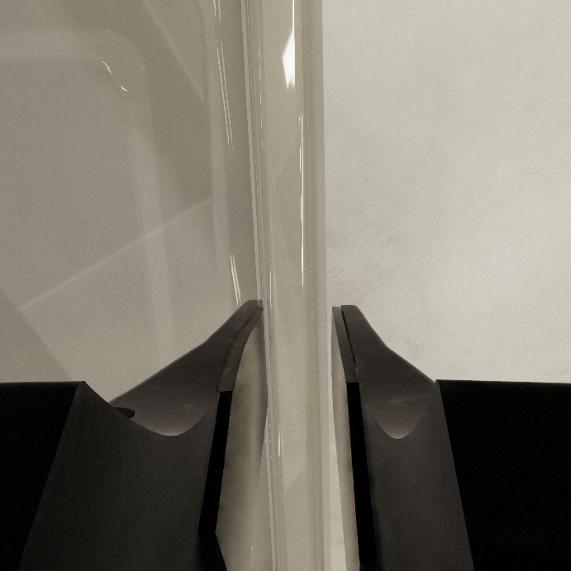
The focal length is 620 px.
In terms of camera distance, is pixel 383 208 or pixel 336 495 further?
pixel 336 495

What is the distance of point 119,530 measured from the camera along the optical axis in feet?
0.14

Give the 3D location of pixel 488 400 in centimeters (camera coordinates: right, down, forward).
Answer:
(1.1, 0.6, 3.4)

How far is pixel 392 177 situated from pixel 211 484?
0.480 feet

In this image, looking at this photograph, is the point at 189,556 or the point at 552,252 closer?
the point at 189,556

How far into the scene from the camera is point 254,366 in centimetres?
11.7

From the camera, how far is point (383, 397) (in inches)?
3.39

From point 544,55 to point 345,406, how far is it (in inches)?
5.71

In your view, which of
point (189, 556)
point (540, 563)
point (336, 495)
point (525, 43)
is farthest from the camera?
point (336, 495)

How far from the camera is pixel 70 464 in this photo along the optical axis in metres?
0.03

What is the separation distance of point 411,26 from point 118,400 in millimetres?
154

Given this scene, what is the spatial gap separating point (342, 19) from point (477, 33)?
0.04m

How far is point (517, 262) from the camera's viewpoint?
0.21 meters

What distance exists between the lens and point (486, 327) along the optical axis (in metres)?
0.22

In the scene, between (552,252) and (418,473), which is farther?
(552,252)

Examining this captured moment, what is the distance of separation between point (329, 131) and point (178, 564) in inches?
6.27

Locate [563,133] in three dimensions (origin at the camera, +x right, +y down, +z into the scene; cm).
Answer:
(8.9, -4.9, 19.5)

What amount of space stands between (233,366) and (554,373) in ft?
0.54

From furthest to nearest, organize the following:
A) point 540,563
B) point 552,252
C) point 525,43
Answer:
1. point 552,252
2. point 525,43
3. point 540,563

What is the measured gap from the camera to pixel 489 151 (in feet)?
0.66

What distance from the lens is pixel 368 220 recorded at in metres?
0.21

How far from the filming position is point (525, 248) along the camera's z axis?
8.26 inches

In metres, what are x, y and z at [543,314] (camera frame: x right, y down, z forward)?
(0.092, 0.010, 0.218)
